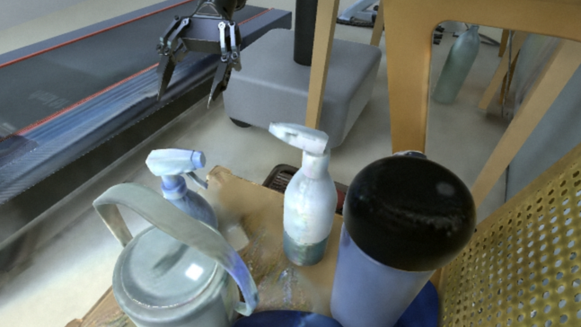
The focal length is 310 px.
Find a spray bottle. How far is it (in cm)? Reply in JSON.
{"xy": [314, 201], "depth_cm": 35.4}
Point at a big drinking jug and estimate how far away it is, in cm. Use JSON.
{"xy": [407, 194], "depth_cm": 23.5}
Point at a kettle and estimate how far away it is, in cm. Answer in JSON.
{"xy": [171, 255], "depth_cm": 33.2}
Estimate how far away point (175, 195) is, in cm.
40.4
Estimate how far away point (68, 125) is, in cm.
88.8
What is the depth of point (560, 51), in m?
0.585
